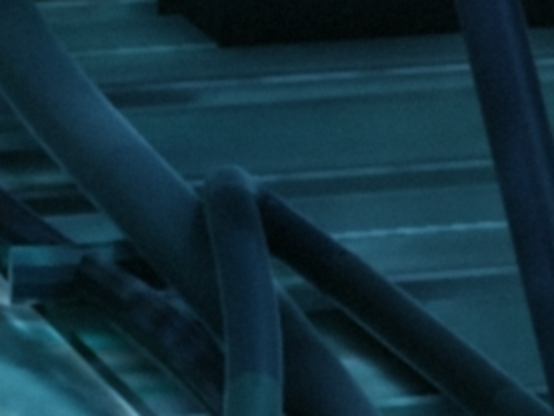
Please compare the thick cable at 157,235 and the spot at pixel 447,67 and say which is nearer to the camera.
It's the thick cable at 157,235.
The spot at pixel 159,411 and the thick cable at 157,235: distance? No need to be exact.
Close to 3 centimetres.
Camera-to-spot at pixel 509,263 range? No need to be exact.
I'd say 76 centimetres.
Is the spot at pixel 475,29 out past 30 centimetres from the camera?
Yes.
How far would I have to move to get from the spot at pixel 297,385 to the spot at pixel 509,263 in a straight line? No need to be exact.
Straight line: 8 centimetres.
How far away does the spot at pixel 297,385 sit from the point where this was shot? No need to be exact.
About 69 centimetres from the camera.
